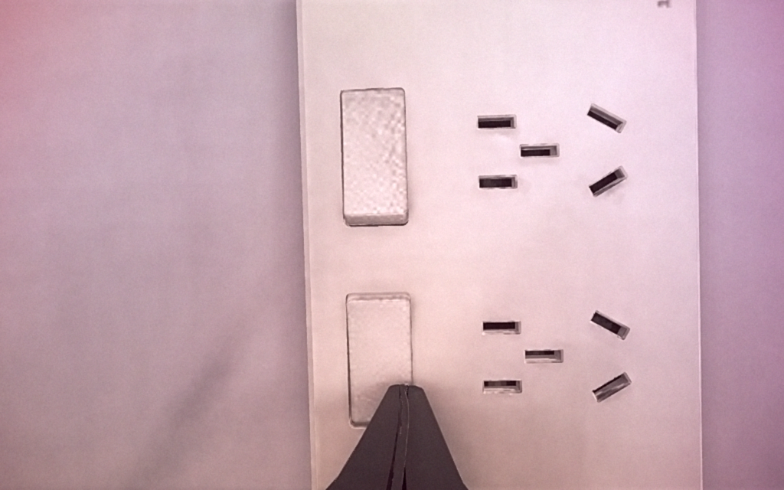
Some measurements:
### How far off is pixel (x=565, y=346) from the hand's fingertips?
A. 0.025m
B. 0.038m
B. 0.038m

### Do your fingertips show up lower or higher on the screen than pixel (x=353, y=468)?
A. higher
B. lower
A. higher

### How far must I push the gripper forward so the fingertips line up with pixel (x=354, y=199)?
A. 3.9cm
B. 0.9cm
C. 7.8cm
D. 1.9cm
D. 1.9cm

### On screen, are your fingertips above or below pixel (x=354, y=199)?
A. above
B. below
B. below

